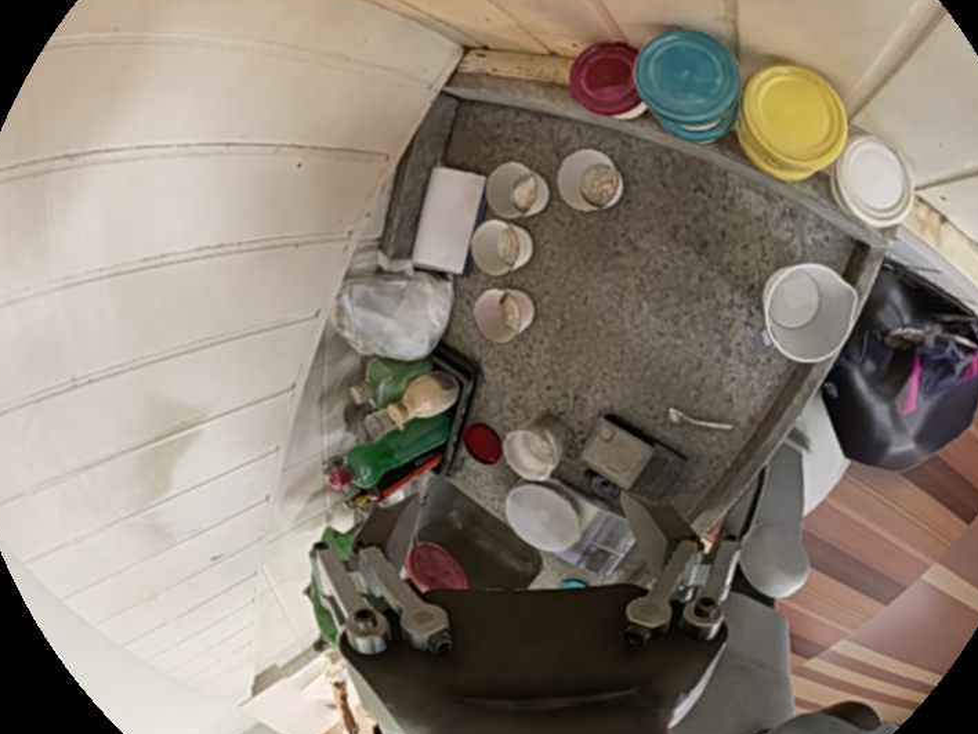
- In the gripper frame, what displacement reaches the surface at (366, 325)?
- Left by 0.223 m, up by 0.081 m, forward by 0.375 m
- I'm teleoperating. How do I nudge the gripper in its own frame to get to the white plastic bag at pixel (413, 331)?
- Left by 0.155 m, up by 0.072 m, forward by 0.404 m
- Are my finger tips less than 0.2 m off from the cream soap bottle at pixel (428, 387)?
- No
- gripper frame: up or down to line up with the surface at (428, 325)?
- Up
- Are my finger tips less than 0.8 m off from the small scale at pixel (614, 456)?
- Yes
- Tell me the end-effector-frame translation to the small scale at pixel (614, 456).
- Right by 0.139 m, down by 0.099 m, forward by 0.307 m
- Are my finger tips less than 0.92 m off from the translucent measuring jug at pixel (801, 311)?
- Yes
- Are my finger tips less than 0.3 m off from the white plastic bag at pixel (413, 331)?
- No
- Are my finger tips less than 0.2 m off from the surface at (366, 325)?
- No
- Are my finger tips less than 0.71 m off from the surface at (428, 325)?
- Yes
